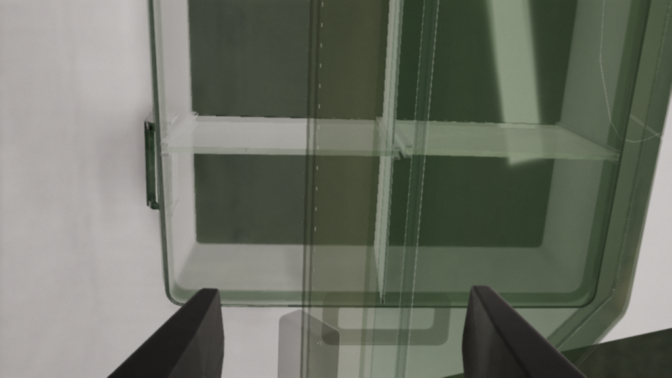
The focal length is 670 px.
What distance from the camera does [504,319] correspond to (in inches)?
3.70

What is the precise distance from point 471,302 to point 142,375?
53mm

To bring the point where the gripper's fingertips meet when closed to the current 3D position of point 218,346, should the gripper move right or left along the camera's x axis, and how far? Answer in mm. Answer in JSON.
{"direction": "left", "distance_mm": 21}

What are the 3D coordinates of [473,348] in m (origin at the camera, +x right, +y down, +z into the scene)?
(0.022, 0.025, 0.106)

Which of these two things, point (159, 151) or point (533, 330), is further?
point (159, 151)

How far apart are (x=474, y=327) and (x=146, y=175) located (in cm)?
12.2

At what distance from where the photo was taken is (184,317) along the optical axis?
0.098 meters

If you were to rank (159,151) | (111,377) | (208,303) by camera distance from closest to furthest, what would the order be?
1. (111,377)
2. (208,303)
3. (159,151)

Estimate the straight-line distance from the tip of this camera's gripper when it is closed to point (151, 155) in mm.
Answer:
101

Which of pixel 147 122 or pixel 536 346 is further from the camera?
pixel 147 122

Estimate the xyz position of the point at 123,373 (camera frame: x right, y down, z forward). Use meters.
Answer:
(-0.026, 0.022, 0.081)

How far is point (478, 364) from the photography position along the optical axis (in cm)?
10.2

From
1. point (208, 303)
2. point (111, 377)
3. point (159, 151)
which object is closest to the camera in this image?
point (111, 377)

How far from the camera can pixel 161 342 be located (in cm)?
9.0

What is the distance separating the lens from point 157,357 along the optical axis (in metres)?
0.086

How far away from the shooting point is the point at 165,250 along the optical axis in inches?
7.48

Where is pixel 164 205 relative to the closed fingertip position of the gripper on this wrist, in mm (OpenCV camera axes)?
(-48, -17, 71)

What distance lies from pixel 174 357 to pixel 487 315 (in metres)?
0.044

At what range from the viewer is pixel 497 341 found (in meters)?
0.091

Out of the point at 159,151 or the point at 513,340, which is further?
the point at 159,151

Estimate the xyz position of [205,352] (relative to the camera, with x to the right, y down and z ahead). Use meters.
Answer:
(-0.020, 0.024, 0.101)

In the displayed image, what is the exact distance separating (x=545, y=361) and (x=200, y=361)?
1.89 inches

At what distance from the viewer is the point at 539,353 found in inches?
3.31

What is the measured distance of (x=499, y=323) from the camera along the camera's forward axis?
0.093m

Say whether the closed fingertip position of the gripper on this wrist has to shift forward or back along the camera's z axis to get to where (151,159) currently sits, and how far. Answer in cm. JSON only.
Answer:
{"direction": "forward", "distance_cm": 8.0}
